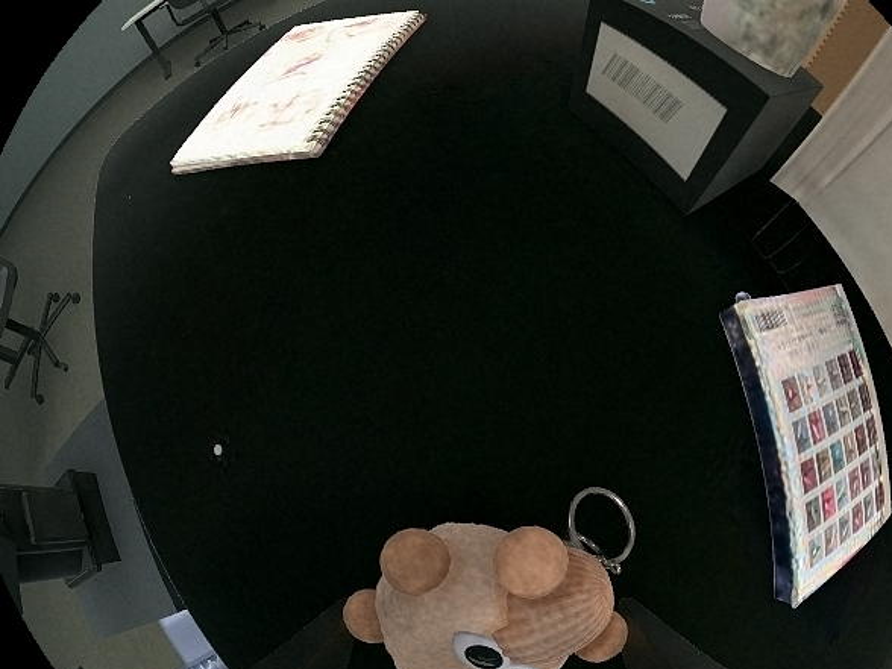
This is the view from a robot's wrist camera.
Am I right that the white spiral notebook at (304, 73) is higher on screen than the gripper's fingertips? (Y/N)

Y.

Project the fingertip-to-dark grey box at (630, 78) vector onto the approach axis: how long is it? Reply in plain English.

The gripper's remaining advance to be level with the dark grey box at (630, 78) is 74 mm.

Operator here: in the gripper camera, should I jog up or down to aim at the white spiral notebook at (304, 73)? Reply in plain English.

In the camera picture, the vertical way to aim at the white spiral notebook at (304, 73) is up.

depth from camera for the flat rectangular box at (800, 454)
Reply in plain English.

The flat rectangular box at (800, 454) sits 115 mm from the camera.

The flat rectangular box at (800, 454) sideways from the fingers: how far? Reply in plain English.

With respect to the gripper tips, the lateral displacement of the flat rectangular box at (800, 454) is 140 mm right.

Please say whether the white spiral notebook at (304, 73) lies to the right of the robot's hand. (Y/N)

N

